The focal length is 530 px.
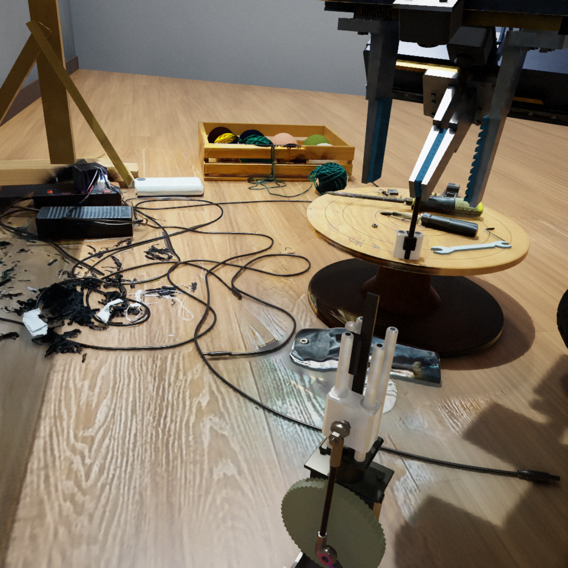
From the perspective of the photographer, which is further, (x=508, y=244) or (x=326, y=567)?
(x=508, y=244)

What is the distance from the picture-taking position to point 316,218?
0.850 meters

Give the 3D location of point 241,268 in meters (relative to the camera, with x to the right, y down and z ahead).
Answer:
(-0.080, -0.030, 0.997)

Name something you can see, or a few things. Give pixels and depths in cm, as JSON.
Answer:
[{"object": "wooden frame stand", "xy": [57, 93], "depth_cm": 132.3}, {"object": "black cable", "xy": [196, 341], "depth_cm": 77.5}, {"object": "tufting gun", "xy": [339, 470], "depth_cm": 39.4}, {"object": "white block", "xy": [409, 244], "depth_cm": 71.4}]

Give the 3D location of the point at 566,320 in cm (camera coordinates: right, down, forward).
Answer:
(38.7, 5.1, 73.0)

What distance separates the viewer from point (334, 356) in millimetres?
748

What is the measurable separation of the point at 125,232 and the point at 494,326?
2.397 ft

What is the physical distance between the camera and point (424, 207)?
35.24 inches

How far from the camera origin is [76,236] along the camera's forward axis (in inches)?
42.52

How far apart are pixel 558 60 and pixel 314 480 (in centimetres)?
34.0

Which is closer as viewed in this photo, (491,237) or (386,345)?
(386,345)

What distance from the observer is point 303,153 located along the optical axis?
59.32 inches

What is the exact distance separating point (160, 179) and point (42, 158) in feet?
1.513

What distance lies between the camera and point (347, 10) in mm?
310

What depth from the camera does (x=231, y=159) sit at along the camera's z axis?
1490mm

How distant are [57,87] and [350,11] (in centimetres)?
121.7

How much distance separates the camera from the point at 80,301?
0.855 metres

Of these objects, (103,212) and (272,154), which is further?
(272,154)
